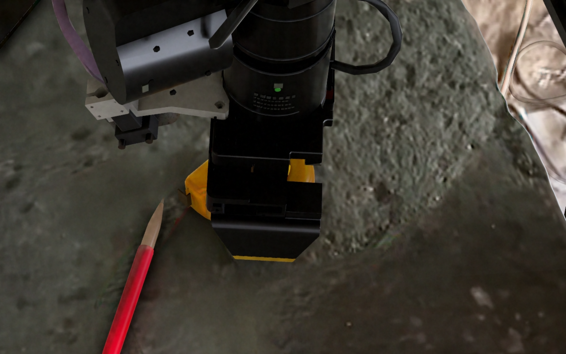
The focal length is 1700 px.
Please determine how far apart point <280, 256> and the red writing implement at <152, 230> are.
10.3 cm
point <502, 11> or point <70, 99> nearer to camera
Point <70, 99>
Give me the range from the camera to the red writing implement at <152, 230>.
102.5 cm
